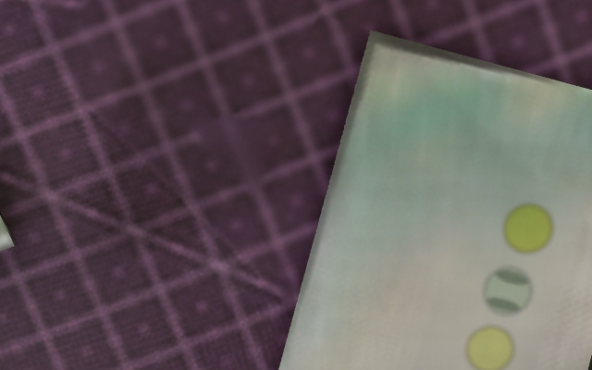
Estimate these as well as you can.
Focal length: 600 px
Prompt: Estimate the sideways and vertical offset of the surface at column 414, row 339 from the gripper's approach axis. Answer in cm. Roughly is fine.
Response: You'd move 2 cm to the right and 2 cm down.

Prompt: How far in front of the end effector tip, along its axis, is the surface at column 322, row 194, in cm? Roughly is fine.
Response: About 3 cm, forward only.

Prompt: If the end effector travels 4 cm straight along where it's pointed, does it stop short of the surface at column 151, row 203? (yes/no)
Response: No.

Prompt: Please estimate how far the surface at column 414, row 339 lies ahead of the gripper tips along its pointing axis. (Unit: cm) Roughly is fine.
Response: Roughly 2 cm.

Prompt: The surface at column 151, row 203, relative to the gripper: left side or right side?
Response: The answer is left.

